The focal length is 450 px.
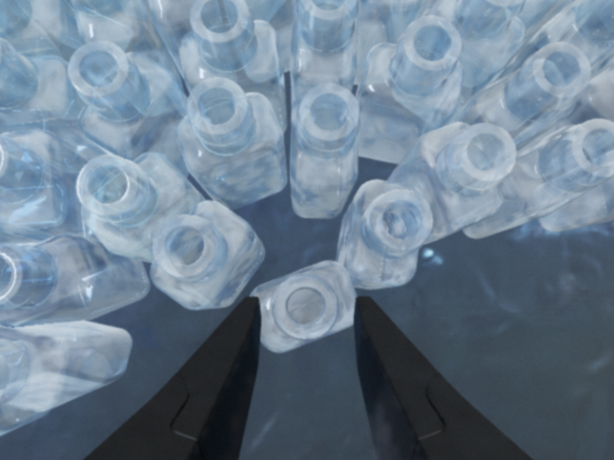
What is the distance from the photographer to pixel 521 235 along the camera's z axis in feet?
0.69

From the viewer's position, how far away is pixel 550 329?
0.673 feet

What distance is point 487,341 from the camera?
0.20 metres

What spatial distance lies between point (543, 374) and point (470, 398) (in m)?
0.04

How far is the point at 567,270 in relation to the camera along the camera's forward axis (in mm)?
210

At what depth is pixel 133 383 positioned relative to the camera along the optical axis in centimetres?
19.8

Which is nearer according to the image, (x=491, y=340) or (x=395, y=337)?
(x=395, y=337)

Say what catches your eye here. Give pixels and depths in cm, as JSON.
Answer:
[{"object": "clear bottle", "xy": [190, 250], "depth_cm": 18.0}]

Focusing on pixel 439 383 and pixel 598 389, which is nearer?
pixel 439 383

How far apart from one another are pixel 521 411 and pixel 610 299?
0.219 ft

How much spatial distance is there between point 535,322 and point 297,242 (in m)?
0.11

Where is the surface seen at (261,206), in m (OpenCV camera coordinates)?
(-0.021, -0.011, 0.211)

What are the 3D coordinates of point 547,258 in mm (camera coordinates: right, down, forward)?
(112, 13, 210)

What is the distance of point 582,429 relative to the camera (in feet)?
0.65

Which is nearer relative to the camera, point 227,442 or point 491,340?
point 227,442

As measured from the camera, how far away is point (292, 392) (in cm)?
19.9

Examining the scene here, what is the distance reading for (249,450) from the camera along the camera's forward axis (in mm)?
195

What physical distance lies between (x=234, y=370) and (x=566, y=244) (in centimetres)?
18.1
